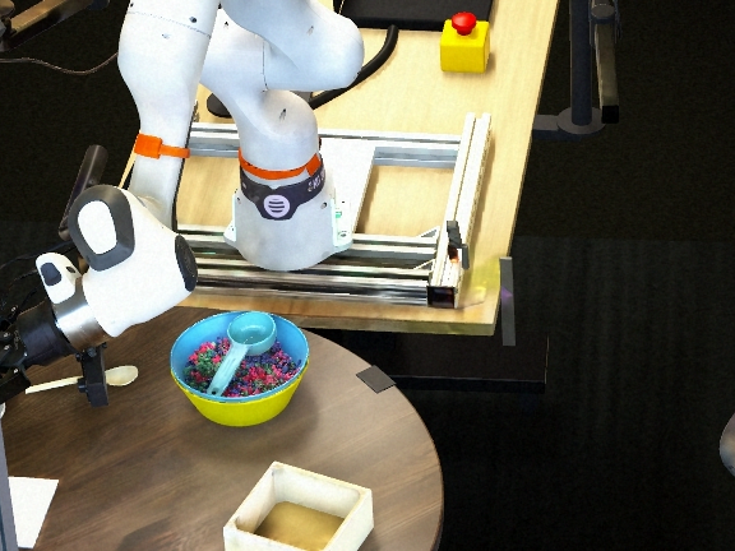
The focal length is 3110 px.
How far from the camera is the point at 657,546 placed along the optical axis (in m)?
5.211

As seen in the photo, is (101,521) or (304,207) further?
(304,207)

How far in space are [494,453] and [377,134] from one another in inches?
36.93

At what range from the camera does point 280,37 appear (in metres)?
4.155

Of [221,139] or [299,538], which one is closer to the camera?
[299,538]

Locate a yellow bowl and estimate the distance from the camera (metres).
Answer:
[221,416], 3.842 metres

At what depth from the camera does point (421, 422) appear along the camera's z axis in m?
3.860

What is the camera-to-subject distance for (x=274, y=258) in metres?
4.411

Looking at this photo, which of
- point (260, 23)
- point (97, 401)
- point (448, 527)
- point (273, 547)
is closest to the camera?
point (273, 547)

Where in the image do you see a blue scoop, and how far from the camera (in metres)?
[257, 339], 3.919 metres

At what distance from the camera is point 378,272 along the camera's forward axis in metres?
4.403

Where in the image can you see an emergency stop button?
(472, 47)

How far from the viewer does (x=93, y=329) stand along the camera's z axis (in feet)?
12.509

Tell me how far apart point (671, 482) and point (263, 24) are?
1539 millimetres

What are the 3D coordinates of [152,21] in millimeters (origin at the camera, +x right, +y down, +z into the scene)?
(-265, -314, 3824)

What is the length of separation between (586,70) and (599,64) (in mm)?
765

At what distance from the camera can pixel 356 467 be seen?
3.800 metres

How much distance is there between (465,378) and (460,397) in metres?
0.160

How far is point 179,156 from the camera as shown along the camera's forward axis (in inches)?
154.40

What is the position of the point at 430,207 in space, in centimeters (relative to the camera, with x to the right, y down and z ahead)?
(9.3, -10.1, 457.8)
